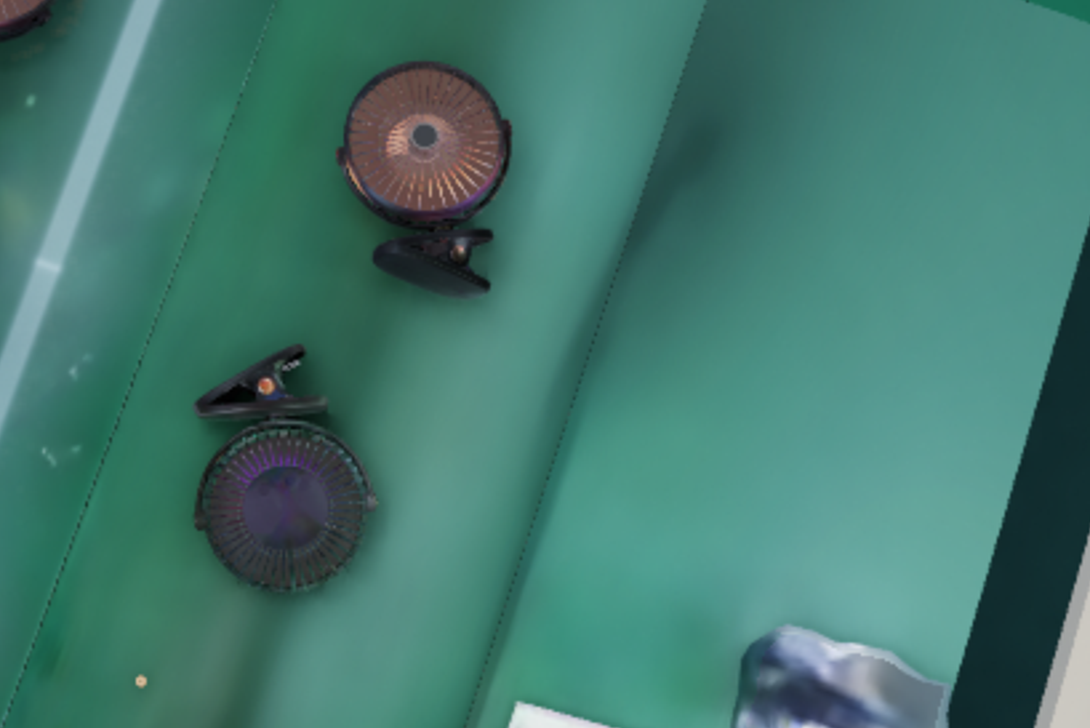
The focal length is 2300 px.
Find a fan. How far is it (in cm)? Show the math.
Position in the image: (398, 166)
Edges: (403, 279), (438, 61)
Span in pixels = √((438 − 403)² + (279 − 61)²) = 221 px
Physical span ≈ 20.8 cm
Distance from the camera = focal length × physical span / span in pixels = 2300 × 20.8 / 221 = 216.5 cm
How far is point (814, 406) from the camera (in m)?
2.16
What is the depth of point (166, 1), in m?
2.17
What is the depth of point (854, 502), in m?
2.15
